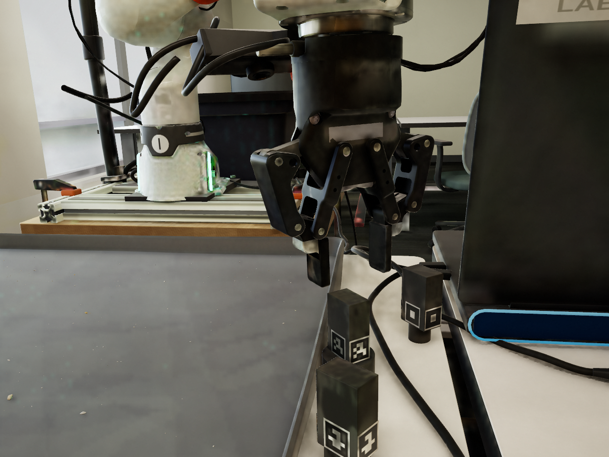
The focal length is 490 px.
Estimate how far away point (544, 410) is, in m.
0.324
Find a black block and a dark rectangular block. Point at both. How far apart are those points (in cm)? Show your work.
Black block: pixel (356, 418), depth ≈ 26.2 cm
Dark rectangular block: pixel (421, 318), depth ≈ 42.6 cm
Offset across the image ≈ 7.7 cm
Depth offset = 42.6 - 26.2 = 16.4 cm
Distance = sqrt(offset across the image^2 + depth offset^2) = sqrt(7.7^2 + 16.4^2) = 18.1 cm
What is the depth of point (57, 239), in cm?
75.0
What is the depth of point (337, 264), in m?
0.569
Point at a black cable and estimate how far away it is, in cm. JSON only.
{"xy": [415, 396], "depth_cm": 34.7}
